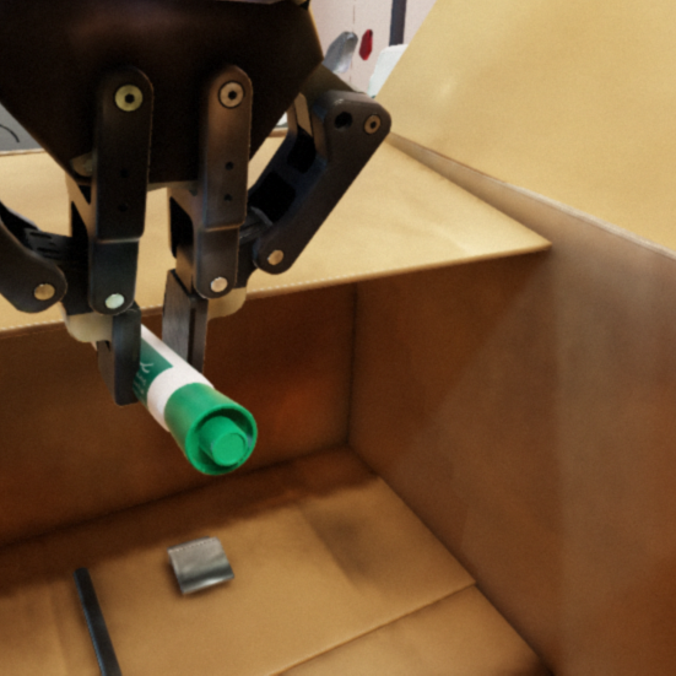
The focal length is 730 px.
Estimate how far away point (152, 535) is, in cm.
48.4
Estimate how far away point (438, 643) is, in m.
0.43
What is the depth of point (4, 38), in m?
0.15
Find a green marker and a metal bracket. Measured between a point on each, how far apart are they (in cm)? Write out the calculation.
Green marker: at (163, 376), depth ≈ 20.5 cm
Metal bracket: at (198, 563), depth ≈ 44.7 cm
Gap across the image ≈ 14.0 cm
Depth gap = 44.7 - 20.5 = 24.2 cm
Distance = sqrt(gap across the image^2 + depth gap^2) = sqrt(14.0^2 + 24.2^2) = 28.0 cm
